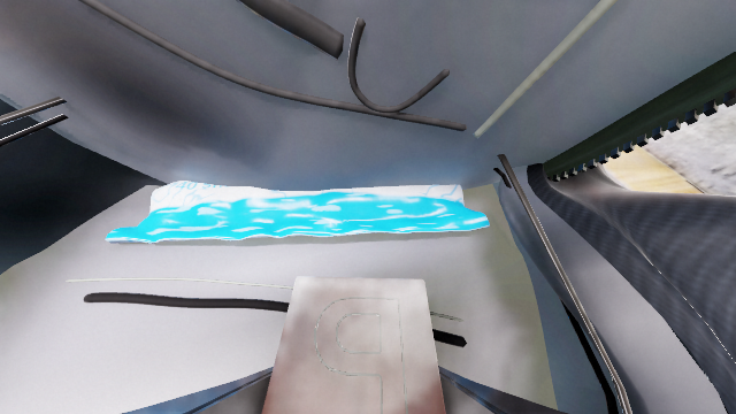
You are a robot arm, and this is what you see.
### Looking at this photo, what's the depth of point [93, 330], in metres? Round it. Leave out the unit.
0.10

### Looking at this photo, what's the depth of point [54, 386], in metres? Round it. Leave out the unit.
0.09

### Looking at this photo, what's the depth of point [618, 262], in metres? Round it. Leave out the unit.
0.07

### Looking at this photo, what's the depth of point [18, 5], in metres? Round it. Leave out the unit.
0.07

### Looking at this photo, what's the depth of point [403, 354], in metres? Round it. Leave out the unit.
0.07

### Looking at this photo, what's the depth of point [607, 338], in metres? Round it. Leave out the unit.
0.07

